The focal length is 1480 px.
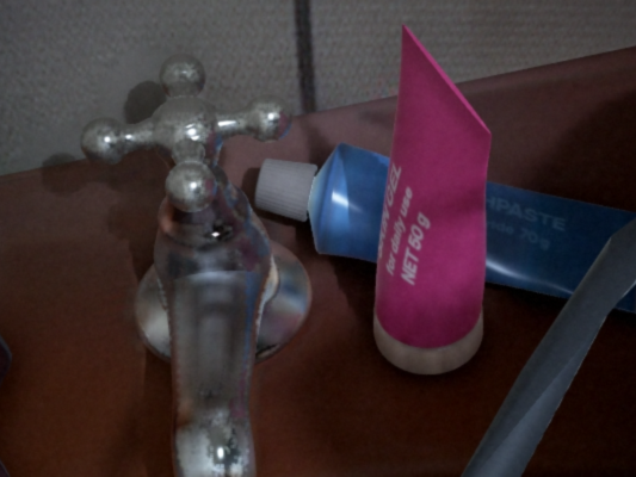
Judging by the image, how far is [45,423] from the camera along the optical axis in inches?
15.77

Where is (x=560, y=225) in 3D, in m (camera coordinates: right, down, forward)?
(0.069, -0.004, 0.420)

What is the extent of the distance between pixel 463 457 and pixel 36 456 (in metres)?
0.113

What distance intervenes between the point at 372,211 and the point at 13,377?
110 mm

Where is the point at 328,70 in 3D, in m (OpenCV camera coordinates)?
(0.003, -0.051, 0.447)

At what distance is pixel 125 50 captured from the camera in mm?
423

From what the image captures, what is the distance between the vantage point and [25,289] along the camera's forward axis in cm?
43.3

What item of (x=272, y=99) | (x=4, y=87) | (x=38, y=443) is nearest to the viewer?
(x=272, y=99)

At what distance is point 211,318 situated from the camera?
0.378 metres

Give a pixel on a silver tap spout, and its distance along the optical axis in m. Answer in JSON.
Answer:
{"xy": [212, 292], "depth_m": 0.386}

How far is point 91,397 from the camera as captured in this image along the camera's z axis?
406 millimetres

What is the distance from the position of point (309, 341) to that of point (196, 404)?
68 millimetres

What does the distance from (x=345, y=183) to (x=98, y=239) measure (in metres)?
0.082

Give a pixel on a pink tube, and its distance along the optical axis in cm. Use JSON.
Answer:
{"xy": [431, 264], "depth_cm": 36.8}

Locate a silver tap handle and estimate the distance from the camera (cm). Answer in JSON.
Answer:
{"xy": [189, 160], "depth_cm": 36.1}

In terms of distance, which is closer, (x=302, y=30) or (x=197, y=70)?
(x=197, y=70)

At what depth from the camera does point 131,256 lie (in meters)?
0.439

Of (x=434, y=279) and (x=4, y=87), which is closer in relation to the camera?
(x=434, y=279)

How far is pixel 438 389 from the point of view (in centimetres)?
40.0

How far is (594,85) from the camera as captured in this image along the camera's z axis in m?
0.458
